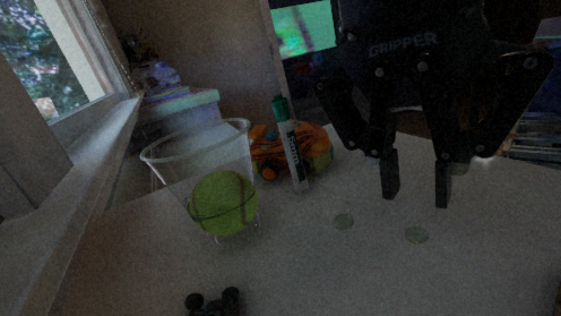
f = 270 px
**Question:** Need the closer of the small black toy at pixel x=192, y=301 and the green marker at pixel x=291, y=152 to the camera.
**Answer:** the small black toy

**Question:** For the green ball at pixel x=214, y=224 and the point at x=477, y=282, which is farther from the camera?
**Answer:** the green ball at pixel x=214, y=224

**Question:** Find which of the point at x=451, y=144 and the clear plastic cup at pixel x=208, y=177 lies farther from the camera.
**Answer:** the clear plastic cup at pixel x=208, y=177

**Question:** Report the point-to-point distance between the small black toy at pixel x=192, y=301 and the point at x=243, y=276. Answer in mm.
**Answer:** around 46 mm

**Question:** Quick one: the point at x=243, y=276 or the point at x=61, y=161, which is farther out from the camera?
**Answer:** the point at x=61, y=161

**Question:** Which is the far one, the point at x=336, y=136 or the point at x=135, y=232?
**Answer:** the point at x=336, y=136

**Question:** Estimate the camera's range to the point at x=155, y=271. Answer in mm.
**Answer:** around 268 mm

